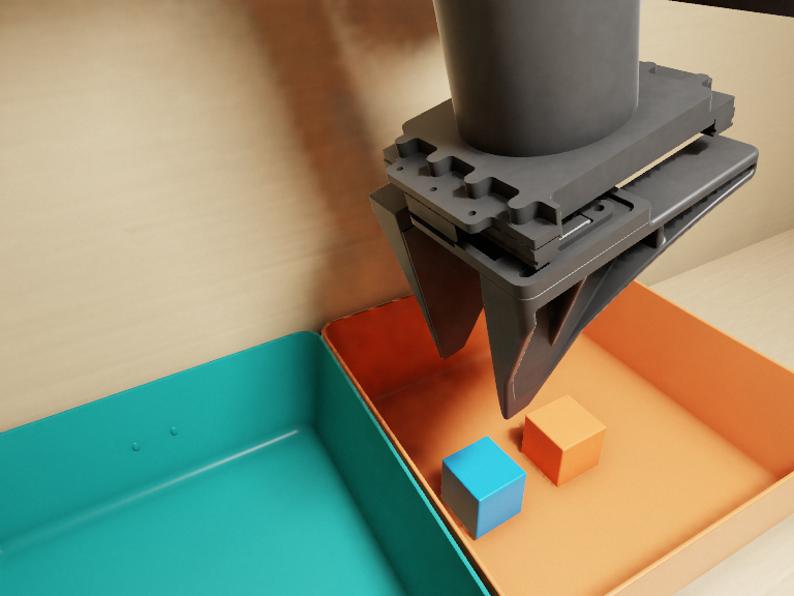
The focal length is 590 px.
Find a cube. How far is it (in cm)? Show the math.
Location: (559, 446)
Edge pixels: (534, 410), (591, 467)
Size in the image = sqrt((591 - 534)^2 + (467 - 410)^2) = 81 px
True size ≈ 4.4 cm
Distance = focal length * true size / size in the image = 590 * 4.4 / 81 = 32.0 cm
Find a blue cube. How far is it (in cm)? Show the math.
Location: (474, 470)
Edge pixels: (461, 449), (506, 521)
Size in the image = sqrt((506 - 461)^2 + (521 - 449)^2) = 85 px
True size ≈ 4.1 cm
Distance = focal length * true size / size in the image = 590 * 4.1 / 85 = 28.5 cm
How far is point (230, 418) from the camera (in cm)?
32.8
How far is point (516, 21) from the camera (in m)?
0.15
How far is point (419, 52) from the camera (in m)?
0.28
